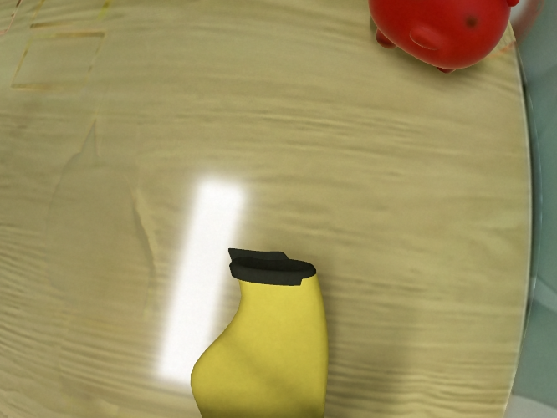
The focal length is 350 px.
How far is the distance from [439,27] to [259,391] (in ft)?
0.733

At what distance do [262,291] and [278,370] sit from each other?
37mm

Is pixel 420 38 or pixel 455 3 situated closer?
pixel 455 3

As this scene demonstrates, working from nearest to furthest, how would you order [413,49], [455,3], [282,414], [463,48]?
[282,414] < [455,3] < [463,48] < [413,49]

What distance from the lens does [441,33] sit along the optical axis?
0.184 m

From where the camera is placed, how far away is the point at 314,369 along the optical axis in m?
0.147

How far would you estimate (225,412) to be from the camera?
14.7 centimetres

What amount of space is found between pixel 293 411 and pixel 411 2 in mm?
233

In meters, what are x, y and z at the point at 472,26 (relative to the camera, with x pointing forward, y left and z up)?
(0.173, -0.117, 0.111)

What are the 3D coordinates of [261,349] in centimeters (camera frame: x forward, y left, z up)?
(14.8, 0.7, -6.2)

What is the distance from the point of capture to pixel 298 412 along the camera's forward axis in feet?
0.482

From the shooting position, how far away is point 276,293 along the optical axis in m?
0.152

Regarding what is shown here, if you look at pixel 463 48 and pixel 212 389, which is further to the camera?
pixel 463 48

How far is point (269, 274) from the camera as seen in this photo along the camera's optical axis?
0.498ft

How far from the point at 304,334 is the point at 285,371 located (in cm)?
1.9

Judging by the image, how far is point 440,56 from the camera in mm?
202

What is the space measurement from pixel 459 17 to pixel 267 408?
23.6 centimetres

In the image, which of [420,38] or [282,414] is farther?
[420,38]

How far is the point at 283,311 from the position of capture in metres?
0.151

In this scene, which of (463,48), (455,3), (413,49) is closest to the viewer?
(455,3)

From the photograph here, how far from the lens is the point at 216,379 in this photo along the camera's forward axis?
0.486ft

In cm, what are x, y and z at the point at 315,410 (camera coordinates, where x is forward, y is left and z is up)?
(14.9, -1.8, -9.5)

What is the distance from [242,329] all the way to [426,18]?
7.94 inches
